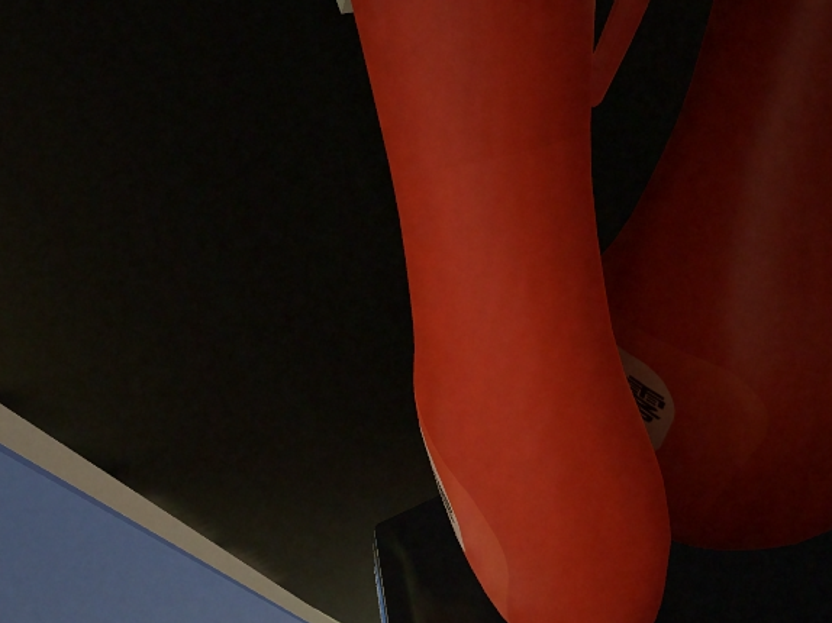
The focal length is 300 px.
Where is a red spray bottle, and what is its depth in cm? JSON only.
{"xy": [548, 512], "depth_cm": 4.5}
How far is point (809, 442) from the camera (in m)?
0.060
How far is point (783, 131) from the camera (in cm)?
4.9
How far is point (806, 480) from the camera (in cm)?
6.4
